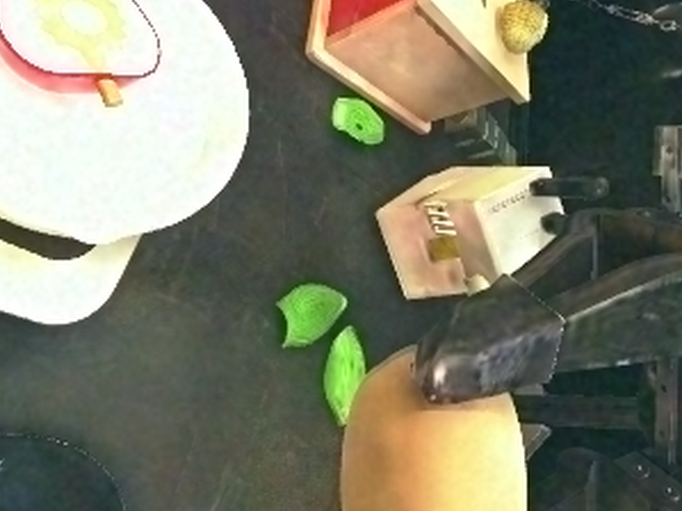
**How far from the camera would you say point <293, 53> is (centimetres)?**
Approximately 35.0 centimetres.

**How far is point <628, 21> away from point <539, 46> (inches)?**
Approximately 5.1 inches.

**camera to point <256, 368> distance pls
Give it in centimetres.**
Approximately 31.3 centimetres.

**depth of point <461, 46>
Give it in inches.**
Approximately 12.7 inches.

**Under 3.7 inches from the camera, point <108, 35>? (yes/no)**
No.

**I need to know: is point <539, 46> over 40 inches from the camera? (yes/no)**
No.

